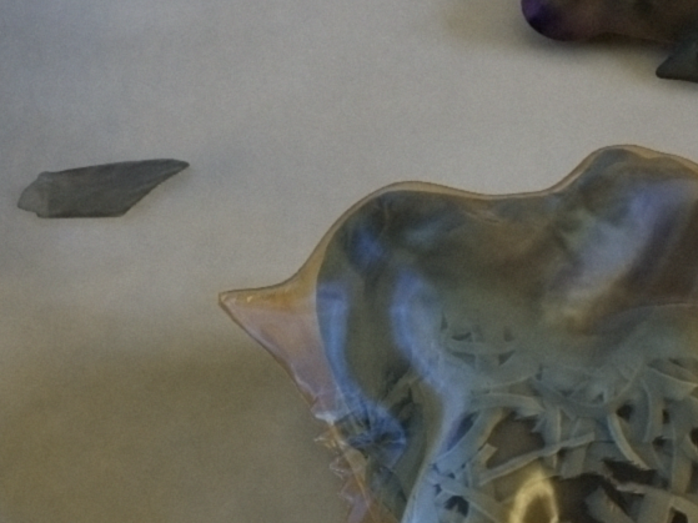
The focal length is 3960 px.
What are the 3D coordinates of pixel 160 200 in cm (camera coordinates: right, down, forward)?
(-7.7, -2.5, 160.8)

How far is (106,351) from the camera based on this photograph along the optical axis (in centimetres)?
152.8

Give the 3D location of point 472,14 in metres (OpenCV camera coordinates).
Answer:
(0.054, -0.107, 1.717)

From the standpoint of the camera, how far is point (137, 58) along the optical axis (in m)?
1.692

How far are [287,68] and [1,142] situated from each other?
130mm

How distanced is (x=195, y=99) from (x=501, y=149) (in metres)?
0.133

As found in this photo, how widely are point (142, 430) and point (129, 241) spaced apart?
0.394 feet

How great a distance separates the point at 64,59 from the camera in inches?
66.58

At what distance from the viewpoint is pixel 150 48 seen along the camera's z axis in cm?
169.8

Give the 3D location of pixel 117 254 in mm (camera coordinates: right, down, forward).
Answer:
(-92, -3, 1579)

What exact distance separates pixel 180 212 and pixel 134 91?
0.090 meters

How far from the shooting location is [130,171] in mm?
1623

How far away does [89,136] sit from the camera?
5.396 ft

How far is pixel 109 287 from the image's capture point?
5.121 feet

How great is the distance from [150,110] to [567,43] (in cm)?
18.4

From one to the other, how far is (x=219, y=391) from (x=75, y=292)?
0.281ft

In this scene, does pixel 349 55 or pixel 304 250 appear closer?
pixel 304 250

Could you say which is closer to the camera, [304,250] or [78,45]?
[304,250]

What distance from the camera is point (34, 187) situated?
161.3 centimetres

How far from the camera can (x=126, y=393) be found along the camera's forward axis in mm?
1507
